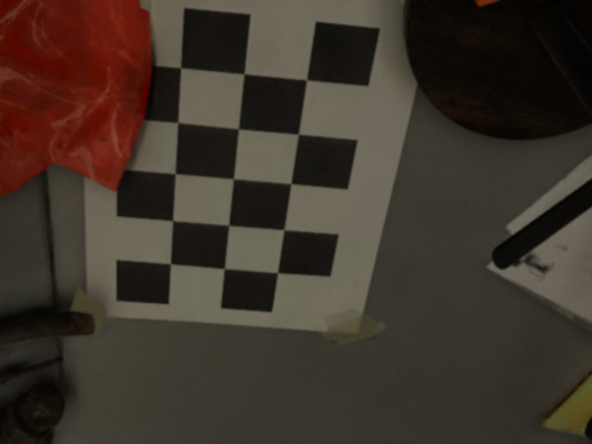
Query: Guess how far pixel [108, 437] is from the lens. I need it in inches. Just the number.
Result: 29.1
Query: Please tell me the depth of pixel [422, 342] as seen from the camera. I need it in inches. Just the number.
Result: 26.9
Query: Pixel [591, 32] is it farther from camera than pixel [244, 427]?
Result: no
